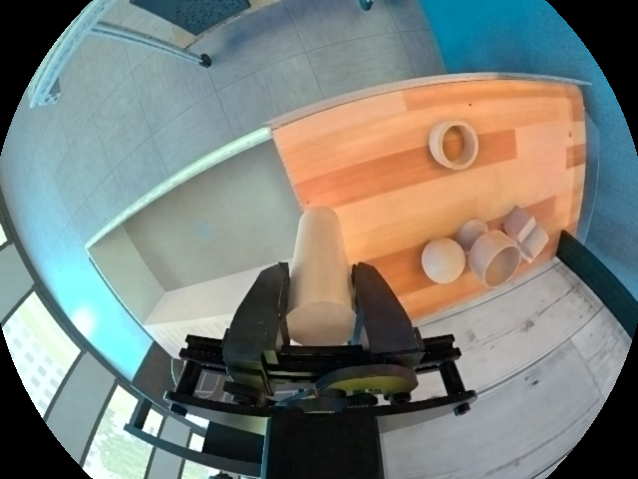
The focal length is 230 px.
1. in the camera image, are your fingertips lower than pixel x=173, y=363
no
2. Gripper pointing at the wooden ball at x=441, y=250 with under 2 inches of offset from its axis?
no
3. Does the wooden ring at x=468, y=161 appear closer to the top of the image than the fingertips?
yes
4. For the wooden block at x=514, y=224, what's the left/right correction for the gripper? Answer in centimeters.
20.0 centimeters right
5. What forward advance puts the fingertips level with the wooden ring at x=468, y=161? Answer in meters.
0.079 meters
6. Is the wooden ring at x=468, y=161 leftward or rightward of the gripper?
right
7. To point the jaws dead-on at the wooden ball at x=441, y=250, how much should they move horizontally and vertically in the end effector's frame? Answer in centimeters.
10.2 centimeters right, then 2.4 centimeters down
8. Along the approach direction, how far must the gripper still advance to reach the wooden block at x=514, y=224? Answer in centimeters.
7.5 centimeters
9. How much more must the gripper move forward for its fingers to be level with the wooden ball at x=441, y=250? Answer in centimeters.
6.3 centimeters
